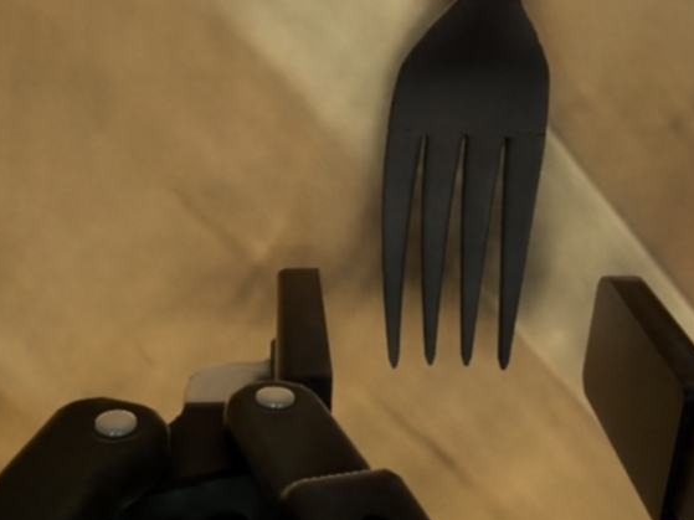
the spot at pixel column 621, row 0 depth: 15.5 centimeters
d(the spot at pixel column 221, row 478, the black utensil at column 474, row 78): 7.5 centimeters
true distance the spot at pixel column 248, row 295 to the spot at pixel column 667, row 253: 7.3 centimeters
estimated depth of the black utensil at column 474, row 78: 15.8 centimeters
camera range to the spot at pixel column 667, row 253: 17.9 centimeters
the spot at pixel column 248, row 295 z-depth: 17.8 centimeters
the spot at pixel column 499, row 143 depth: 16.4 centimeters
depth of the spot at pixel column 221, row 478: 11.6 centimeters
